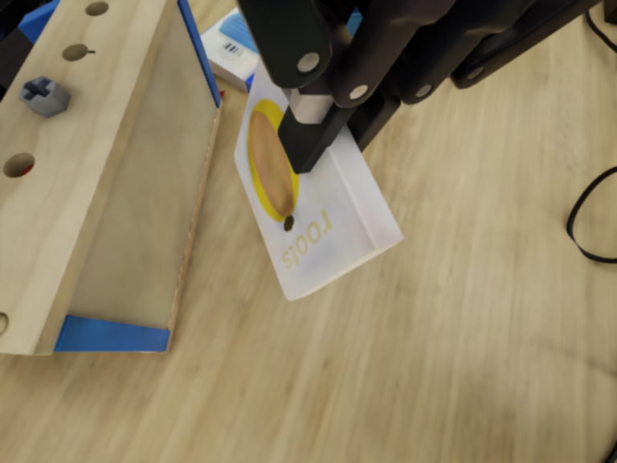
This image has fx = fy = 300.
please estimate depth for the grey bolt near <41, 88>
Answer in cm. Just the number.
Answer: 15.5
Give me the depth of the spot at <240, 364>. Answer in cm. Just the number.
Answer: 22.2
Which is closer: the spot at <75, 287>, the spot at <221, 284>?
Answer: spot at <75, 287>
Need the closer of the spot at <78, 124> and the spot at <262, 461> to the camera.
Answer: spot at <78, 124>
